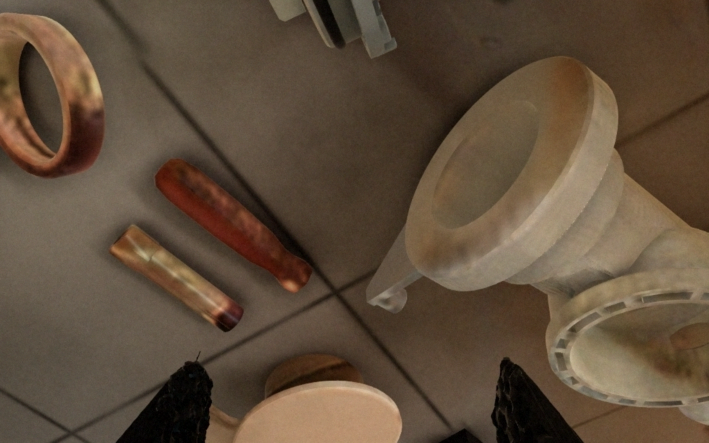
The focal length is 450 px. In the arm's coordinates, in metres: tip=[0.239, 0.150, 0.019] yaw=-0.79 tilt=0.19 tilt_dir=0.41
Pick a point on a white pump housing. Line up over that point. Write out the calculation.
White pump housing: pixel (482, 219)
Going straight down, the gripper lands at: (335, 184)
Gap right in the image ~ 0.043 m
Gap up in the image ~ 0.024 m, ignoring height (the point only appears below the landing spot because of the viewpoint)
Image right, in the arm's axes = (cos(yaw), sin(yaw)) = (cos(-0.79), sin(-0.79)) = (0.704, -0.710)
Image up, in the arm's axes = (-sin(yaw), cos(yaw)) = (0.710, 0.704)
Move = gap right * image right + gap up * image up = 0.043 * (0.704, -0.710) + 0.024 * (0.710, 0.704) = (0.047, -0.014) m
New position = tip + move = (0.239, 0.150) + (0.047, -0.014) = (0.286, 0.136) m
Length of the move = sqrt(0.047**2 + (-0.014)**2) = 0.049 m
Lined up already (within 0.02 m)? 0.049 >= 0.02, so no
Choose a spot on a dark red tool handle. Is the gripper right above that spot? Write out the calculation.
Dark red tool handle: pixel (191, 194)
Going straight down, the gripper lands at: (335, 184)
Gap right in the image ~ -0.061 m
Gap up in the image ~ 0.007 m, ignoring height (the point only appears below the landing spot because of the viewpoint)
Image right, in the arm's axes = (cos(yaw), sin(yaw)) = (cos(-0.79), sin(-0.79)) = (0.704, -0.710)
Image up, in the arm's axes = (-sin(yaw), cos(yaw)) = (0.710, 0.704)
Move = gap right * image right + gap up * image up = -0.061 * (0.704, -0.710) + 0.007 * (0.710, 0.704) = (-0.038, 0.048) m
New position = tip + move = (0.239, 0.150) + (-0.038, 0.048) = (0.201, 0.198) m
Length of the move = sqrt((-0.038)**2 + 0.048**2) = 0.061 m
Lined up (within 0.02 m)? 0.061 >= 0.02, so no
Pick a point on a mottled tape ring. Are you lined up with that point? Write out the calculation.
Mottled tape ring: pixel (16, 139)
Going straight down, the gripper lands at: (335, 184)
Gap right in the image ~ -0.123 m
Gap up in the image ~ 0.032 m
Image right, in the arm's axes = (cos(yaw), sin(yaw)) = (cos(-0.79), sin(-0.79)) = (0.704, -0.710)
Image up, in the arm's axes = (-sin(yaw), cos(yaw)) = (0.710, 0.704)
Move = gap right * image right + gap up * image up = -0.123 * (0.704, -0.710) + 0.032 * (0.710, 0.704) = (-0.064, 0.110) m
New position = tip + move = (0.239, 0.150) + (-0.064, 0.110) = (0.175, 0.260) m
Length of the move = sqrt((-0.064)**2 + 0.110**2) = 0.127 m
Lined up (within 0.02 m)? 0.127 >= 0.02, so no
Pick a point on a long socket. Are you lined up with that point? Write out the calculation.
Long socket: pixel (183, 280)
Going straight down, the gripper lands at: (335, 184)
Gap right in the image ~ -0.075 m
Gap up in the image ~ -0.042 m
Image right, in the arm's axes = (cos(yaw), sin(yaw)) = (cos(-0.79), sin(-0.79)) = (0.704, -0.710)
Image up, in the arm's axes = (-sin(yaw), cos(yaw)) = (0.710, 0.704)
Move = gap right * image right + gap up * image up = -0.075 * (0.704, -0.710) + (-0.042) * (0.710, 0.704) = (-0.083, 0.024) m
New position = tip + move = (0.239, 0.150) + (-0.083, 0.024) = (0.156, 0.174) m
Length of the move = sqrt((-0.083)**2 + 0.024**2) = 0.086 m
Lined up (within 0.02 m)? 0.086 >= 0.02, so no
